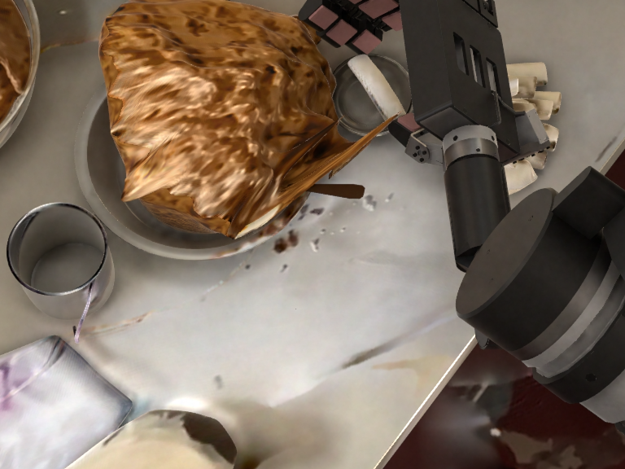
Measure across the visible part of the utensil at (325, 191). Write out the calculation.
True size ≈ 5.5 cm
Opposite edges: (305, 191), (364, 191)
Size in the image = 364 − 305 = 59 px
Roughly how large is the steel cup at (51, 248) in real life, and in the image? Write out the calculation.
True size ≈ 11.1 cm
Opposite edges: (19, 219), (107, 298)
Size in the image = √((107 − 19)² + (298 − 219)²) = 118 px
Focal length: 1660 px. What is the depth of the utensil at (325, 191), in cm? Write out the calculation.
Depth = focal length × true size / size in the image = 1660 × 5.5 / 59 = 154.7 cm
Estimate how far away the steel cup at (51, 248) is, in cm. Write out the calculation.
Depth = focal length × true size / size in the image = 1660 × 11.1 / 118 = 156.2 cm
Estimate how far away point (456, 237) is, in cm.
133.4
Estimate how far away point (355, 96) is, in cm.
160.3
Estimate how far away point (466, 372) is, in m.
2.37
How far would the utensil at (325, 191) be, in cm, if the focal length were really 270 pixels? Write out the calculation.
Depth = focal length × true size / size in the image = 270 × 5.5 / 59 = 25.2 cm
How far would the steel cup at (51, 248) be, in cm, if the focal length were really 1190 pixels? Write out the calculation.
Depth = focal length × true size / size in the image = 1190 × 11.1 / 118 = 111.9 cm
